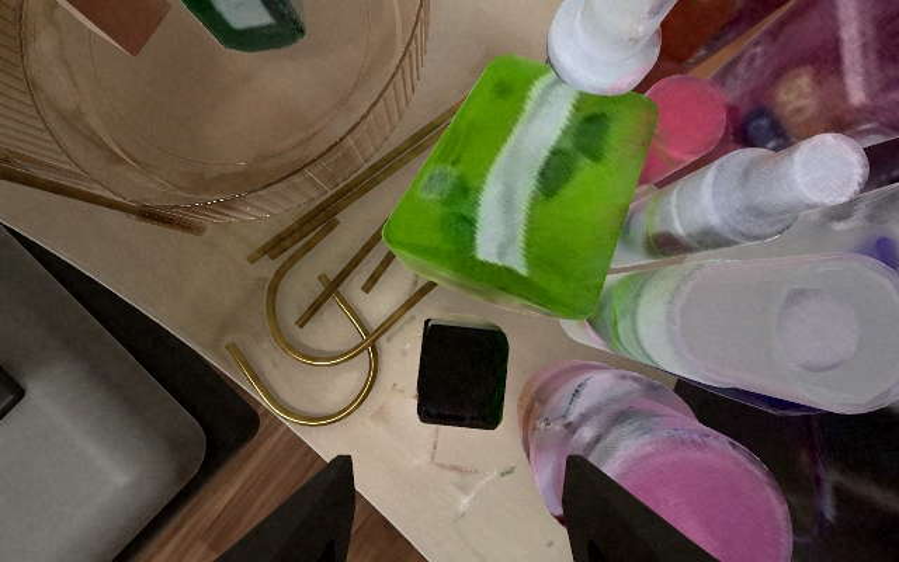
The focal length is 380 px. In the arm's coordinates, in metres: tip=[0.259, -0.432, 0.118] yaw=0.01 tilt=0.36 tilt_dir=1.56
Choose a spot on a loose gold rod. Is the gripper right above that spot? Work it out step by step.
Loose gold rod: pixel (364, 249)
Spot straight below the gripper: (455, 423)
Gap right in the image: about -0.050 m
Gap up in the image: about 0.069 m
Image right, in the arm's axes = (cos(yaw), sin(yaw)) = (cos(0.01), sin(0.01)) = (1.000, 0.010)
Image up, in the arm's axes = (-sin(yaw), cos(yaw)) = (-0.010, 1.000)
Move = gap right * image right + gap up * image up = -0.050 * (1.000, 0.010) + 0.069 * (-0.010, 1.000) = (-0.051, 0.069) m
Target = tip + move = (0.259, -0.432) + (-0.051, 0.069) = (0.208, -0.363) m
Length of the move = sqrt((-0.051)^2 + 0.069^2) = 0.086 m
Lined up (within 0.02 m)? 0.086 >= 0.02, so no
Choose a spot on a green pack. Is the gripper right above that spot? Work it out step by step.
Green pack: pixel (558, 208)
Spot straight below the gripper: (455, 423)
Gap right in the image: about 0.039 m
Gap up in the image: about 0.073 m
Image right, in the arm's axes = (cos(yaw), sin(yaw)) = (cos(0.01), sin(0.01)) = (1.000, 0.010)
Image up, in the arm's axes = (-sin(yaw), cos(yaw)) = (-0.010, 1.000)
Move = gap right * image right + gap up * image up = 0.039 * (1.000, 0.010) + 0.073 * (-0.010, 1.000) = (0.038, 0.073) m
Target = tip + move = (0.259, -0.432) + (0.038, 0.073) = (0.297, -0.359) m
Length of the move = sqrt(0.038^2 + 0.073^2) = 0.082 m
Lined up (within 0.02 m)? 0.082 >= 0.02, so no
